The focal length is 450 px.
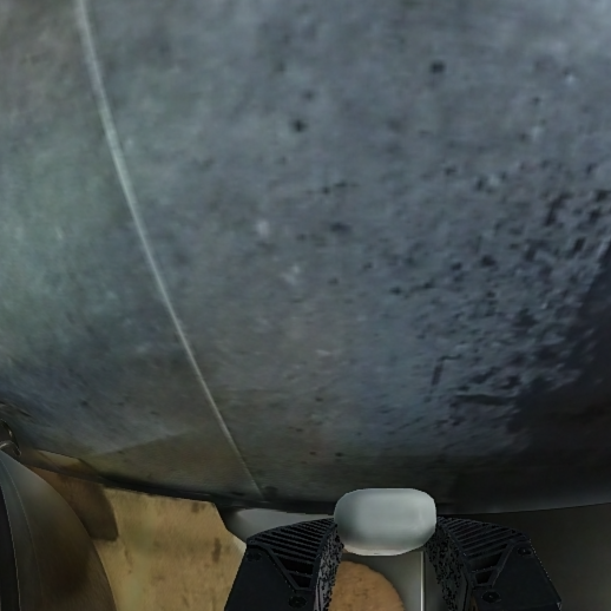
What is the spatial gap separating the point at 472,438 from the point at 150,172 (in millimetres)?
245

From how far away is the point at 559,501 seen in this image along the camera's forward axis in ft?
1.203

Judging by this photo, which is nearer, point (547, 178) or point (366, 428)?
point (547, 178)

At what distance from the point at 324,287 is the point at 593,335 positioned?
0.444ft

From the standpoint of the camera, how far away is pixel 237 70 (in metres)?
0.126

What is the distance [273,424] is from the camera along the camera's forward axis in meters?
0.281

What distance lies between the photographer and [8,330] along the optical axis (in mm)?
244

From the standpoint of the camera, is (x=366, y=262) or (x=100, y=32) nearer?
(x=100, y=32)

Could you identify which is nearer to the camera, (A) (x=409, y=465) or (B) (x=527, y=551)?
(B) (x=527, y=551)

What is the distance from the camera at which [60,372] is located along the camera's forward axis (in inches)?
10.62

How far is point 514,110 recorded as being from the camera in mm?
122

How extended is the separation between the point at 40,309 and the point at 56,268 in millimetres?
41

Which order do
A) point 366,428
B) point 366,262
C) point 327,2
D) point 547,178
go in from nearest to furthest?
point 327,2, point 547,178, point 366,262, point 366,428

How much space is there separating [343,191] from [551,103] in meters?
0.077

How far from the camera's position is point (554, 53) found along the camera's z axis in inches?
4.16

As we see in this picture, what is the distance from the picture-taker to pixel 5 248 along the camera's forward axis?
0.192 m

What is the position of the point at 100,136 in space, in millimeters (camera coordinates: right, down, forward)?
(-76, -61, 146)

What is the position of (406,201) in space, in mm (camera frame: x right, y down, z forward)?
(35, -37, 153)

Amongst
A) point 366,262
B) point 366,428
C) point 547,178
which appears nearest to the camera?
point 547,178

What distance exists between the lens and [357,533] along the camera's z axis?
0.141 meters

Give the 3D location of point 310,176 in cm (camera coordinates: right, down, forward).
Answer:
(0.1, -4.4, 15.1)

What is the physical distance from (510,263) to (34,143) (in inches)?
7.69

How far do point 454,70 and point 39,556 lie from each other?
1.237ft
